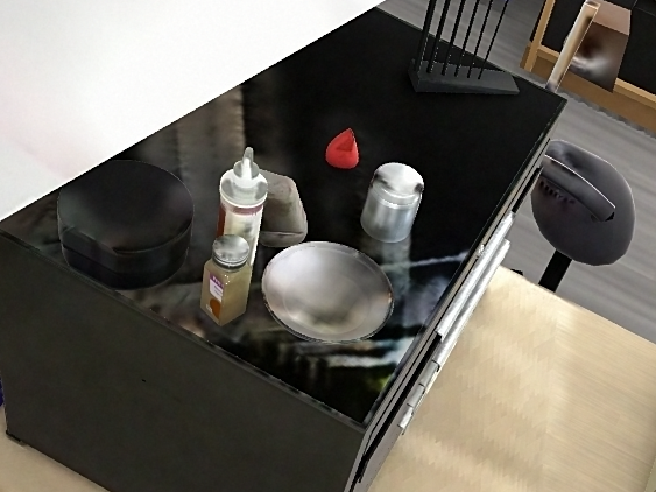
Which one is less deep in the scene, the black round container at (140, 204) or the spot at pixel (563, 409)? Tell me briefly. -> Closer: the black round container at (140, 204)
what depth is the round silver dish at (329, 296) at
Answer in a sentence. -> That's 40.7 inches.
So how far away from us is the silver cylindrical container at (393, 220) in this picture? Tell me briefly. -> Roughly 42.8 inches.
